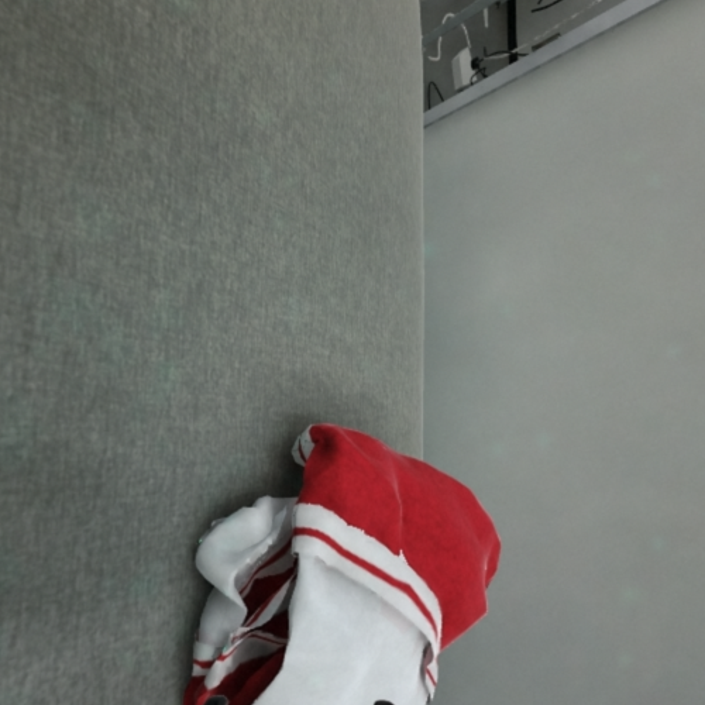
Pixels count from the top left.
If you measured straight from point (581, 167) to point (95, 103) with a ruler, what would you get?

Around 61.6 cm.

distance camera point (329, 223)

Around 25.3 cm.

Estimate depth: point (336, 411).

Around 23.5 cm.

